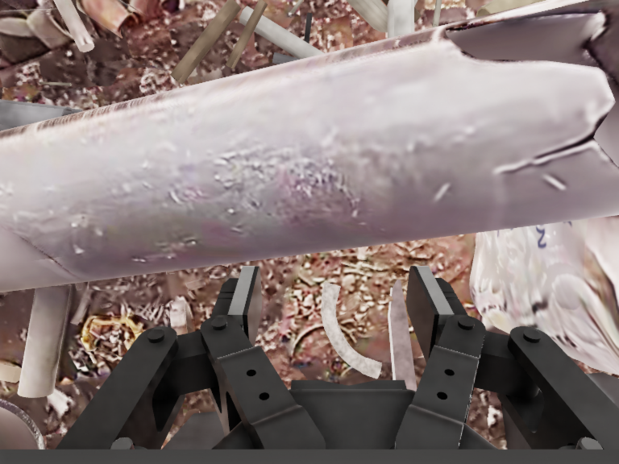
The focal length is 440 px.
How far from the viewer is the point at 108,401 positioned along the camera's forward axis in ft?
0.364

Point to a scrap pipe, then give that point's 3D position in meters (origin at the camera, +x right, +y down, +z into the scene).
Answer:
(24, 21), at (-0.377, -0.279, 0.582)

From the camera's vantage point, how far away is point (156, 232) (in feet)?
0.802

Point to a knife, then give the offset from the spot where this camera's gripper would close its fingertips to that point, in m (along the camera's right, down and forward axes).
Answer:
[400, 335], offset (0.115, 0.119, 0.418)

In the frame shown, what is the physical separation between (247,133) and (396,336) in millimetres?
454

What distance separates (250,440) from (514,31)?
0.257 meters

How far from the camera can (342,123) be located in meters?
0.207

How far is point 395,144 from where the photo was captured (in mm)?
202

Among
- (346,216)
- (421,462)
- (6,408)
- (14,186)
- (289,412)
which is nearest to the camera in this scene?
(421,462)

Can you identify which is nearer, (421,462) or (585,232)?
(421,462)

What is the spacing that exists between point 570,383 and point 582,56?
231 millimetres

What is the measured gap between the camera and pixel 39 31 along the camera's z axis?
1.931 feet

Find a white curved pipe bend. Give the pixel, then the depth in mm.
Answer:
[335, 337], 592 mm

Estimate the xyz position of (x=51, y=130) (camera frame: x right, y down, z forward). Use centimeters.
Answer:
(-15.5, -6.1, 26.4)

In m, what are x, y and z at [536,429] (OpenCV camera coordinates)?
(0.065, 0.057, 0.127)

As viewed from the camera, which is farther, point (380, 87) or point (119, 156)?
point (119, 156)

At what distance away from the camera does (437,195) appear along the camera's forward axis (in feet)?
0.687

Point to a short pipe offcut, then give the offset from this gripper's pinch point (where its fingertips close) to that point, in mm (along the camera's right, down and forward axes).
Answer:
(34, 367), offset (-377, 158, 401)

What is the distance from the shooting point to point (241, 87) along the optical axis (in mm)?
233

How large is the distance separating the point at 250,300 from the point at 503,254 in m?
0.405

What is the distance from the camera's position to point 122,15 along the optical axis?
57.7 centimetres
